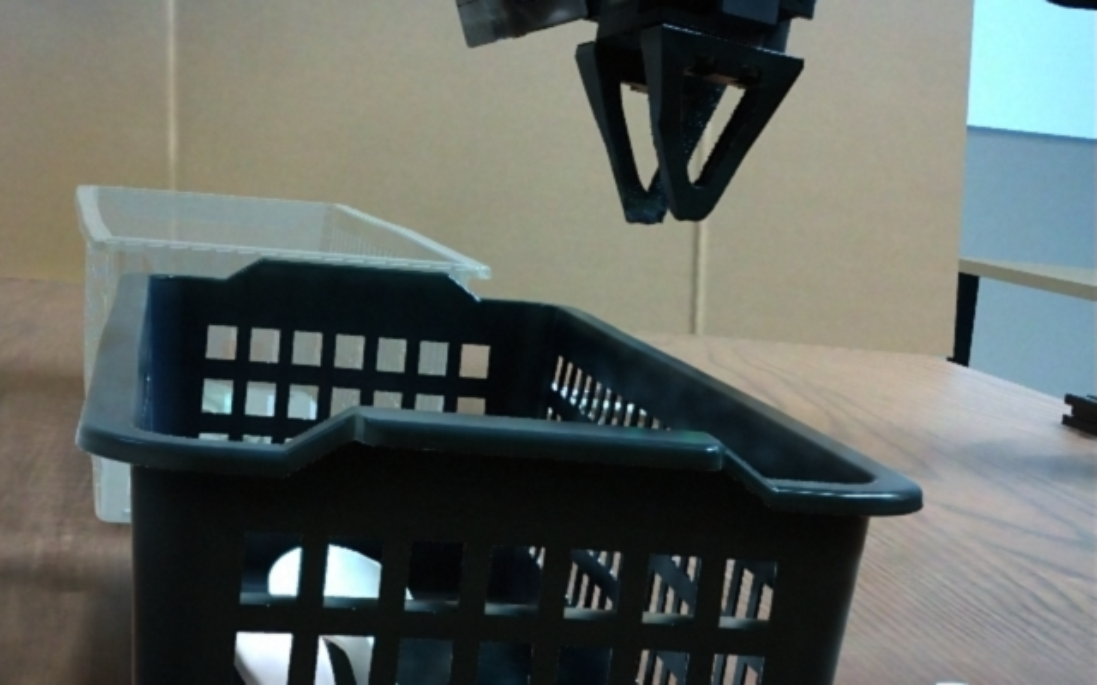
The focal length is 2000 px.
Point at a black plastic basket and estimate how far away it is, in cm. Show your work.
Pixel: (729, 459)
Opposite edges: (130, 470), (893, 470)
Size in pixels = 893 − 130 = 763 px
True size ≈ 12.0 cm
Distance = focal length × true size ÷ size in pixels = 2000 × 12.0 ÷ 763 = 31.5 cm
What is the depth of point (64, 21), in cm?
136.1
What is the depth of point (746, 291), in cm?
148.5
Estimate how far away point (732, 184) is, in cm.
147.5
